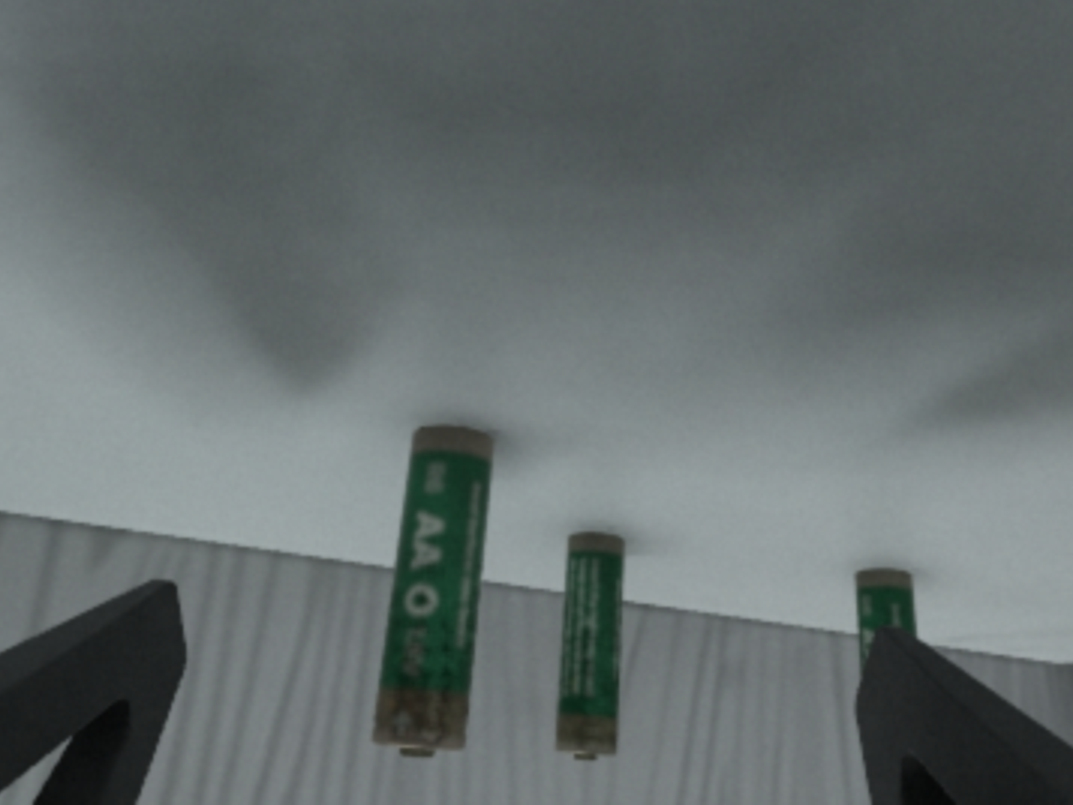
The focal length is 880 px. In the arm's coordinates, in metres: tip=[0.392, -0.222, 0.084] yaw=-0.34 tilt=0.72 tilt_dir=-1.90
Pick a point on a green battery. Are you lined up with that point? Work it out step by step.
Green battery: pixel (428, 578)
Spot straight below the gripper: (538, 384)
Error right in the image ≈ -0.015 m
Error up in the image ≈ -0.017 m
Image right, in the arm's axes = (cos(yaw), sin(yaw)) = (cos(-0.34), sin(-0.34)) = (0.943, -0.333)
Image up, in the arm's axes = (-sin(yaw), cos(yaw)) = (0.333, 0.943)
Move = error right × image right + error up × image up = -0.015 × (0.943, -0.333) + (-0.017) × (0.333, 0.943) = (-0.020, -0.011) m
Target = tip + move = (0.392, -0.222) + (-0.020, -0.011) = (0.372, -0.233) m
Length of the move = √((-0.020)² + (-0.011)²) = 0.023 m
Lined up (within 0.02 m)? 0.023 ≥ 0.02, so no
